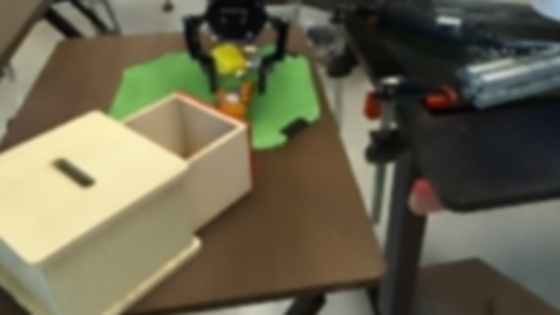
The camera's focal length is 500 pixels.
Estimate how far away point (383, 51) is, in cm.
81.1
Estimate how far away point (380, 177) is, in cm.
72.3
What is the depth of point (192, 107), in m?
0.57
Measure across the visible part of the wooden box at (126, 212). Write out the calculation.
Physical size ≈ 18.4 cm
Edges: (78, 117), (161, 279)
Size in pixels = √((161 - 78)² + (279 - 117)²) = 182 px
